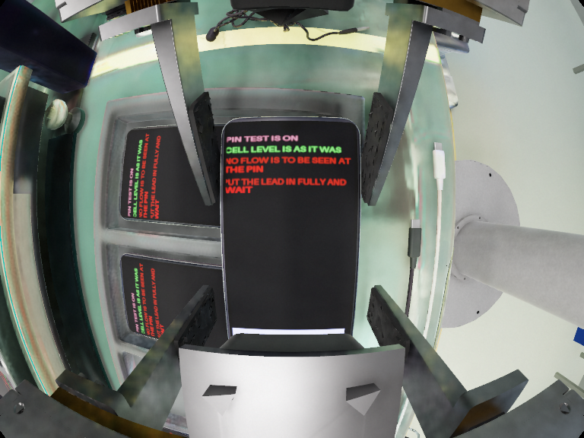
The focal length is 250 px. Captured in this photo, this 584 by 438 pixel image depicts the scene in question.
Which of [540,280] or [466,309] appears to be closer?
[540,280]

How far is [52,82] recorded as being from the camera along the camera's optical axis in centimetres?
13.6

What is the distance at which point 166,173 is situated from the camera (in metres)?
0.162

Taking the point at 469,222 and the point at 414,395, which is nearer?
the point at 414,395

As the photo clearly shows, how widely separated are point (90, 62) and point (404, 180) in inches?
12.86

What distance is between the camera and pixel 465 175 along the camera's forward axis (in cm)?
57.4

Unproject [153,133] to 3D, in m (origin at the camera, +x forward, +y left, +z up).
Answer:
(0.160, 0.104, 0.064)

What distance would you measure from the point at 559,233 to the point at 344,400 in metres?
0.553

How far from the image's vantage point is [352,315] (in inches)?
5.12

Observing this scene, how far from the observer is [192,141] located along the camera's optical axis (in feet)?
0.310

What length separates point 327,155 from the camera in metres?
0.123

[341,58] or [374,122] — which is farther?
[341,58]

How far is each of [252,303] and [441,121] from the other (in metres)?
0.201

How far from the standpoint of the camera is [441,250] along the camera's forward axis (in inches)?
7.09

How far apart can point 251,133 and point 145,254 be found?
13.2cm

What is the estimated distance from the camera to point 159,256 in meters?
0.175

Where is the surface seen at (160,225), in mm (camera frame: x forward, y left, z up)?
(173, 101, -5)
